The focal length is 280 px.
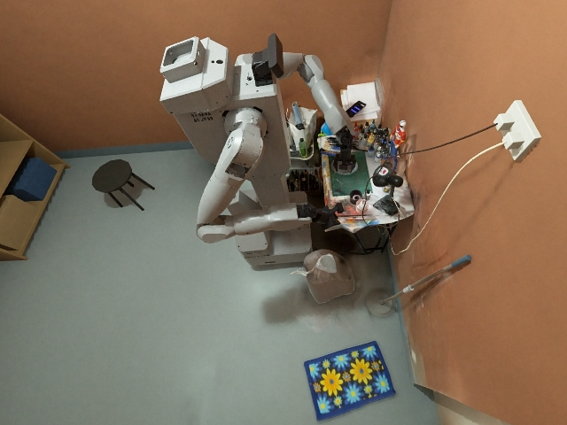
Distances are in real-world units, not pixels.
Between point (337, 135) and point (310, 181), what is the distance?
3.069 feet

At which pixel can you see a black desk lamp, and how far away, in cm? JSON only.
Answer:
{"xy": [390, 210], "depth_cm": 136.8}

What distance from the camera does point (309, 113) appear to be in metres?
2.294

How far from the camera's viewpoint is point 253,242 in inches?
71.72

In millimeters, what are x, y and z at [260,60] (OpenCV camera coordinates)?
(-73, -499, 913)

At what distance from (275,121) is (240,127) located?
139 millimetres

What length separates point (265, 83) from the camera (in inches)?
37.65

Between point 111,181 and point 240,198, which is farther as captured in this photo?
point 111,181

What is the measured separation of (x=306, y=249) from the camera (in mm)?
1886

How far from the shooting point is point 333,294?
6.111 feet

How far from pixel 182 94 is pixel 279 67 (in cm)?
31.6

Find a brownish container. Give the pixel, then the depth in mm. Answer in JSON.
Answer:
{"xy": [324, 286], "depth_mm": 1807}

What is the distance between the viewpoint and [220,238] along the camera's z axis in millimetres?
1195

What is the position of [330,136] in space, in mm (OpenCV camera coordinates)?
(297, -474, 1717)

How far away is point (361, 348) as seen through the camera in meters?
1.762

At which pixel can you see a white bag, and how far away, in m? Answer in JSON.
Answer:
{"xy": [307, 119], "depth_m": 2.366}

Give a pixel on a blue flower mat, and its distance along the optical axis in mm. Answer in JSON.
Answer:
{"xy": [340, 374], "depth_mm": 1709}

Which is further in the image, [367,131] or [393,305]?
[393,305]

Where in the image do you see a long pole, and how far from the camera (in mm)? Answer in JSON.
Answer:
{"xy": [377, 300], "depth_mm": 1861}

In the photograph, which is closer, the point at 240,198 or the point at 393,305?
the point at 240,198

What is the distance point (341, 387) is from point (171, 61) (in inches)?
74.68

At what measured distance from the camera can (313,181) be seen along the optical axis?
7.741 feet
